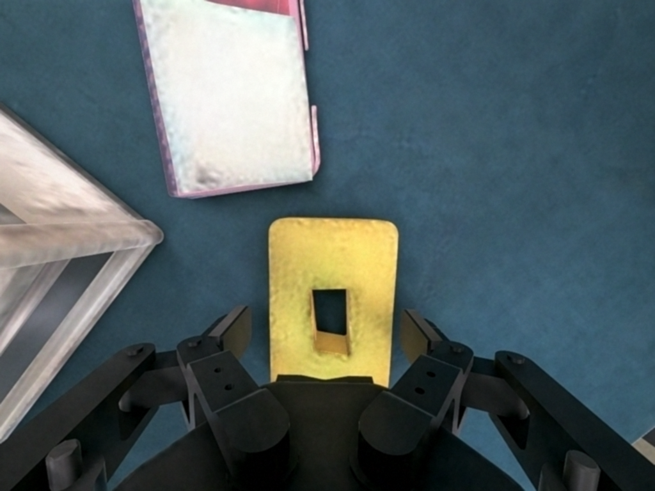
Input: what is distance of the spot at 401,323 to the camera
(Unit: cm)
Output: 13.8cm.
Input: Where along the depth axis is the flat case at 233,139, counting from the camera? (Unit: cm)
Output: 12.7cm.
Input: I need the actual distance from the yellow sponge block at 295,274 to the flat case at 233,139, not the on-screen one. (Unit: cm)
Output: 7.8cm.
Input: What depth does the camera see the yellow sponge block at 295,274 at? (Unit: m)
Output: 0.135m.
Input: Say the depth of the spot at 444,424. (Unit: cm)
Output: 7.5cm.
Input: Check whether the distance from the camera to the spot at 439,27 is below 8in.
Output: Yes.
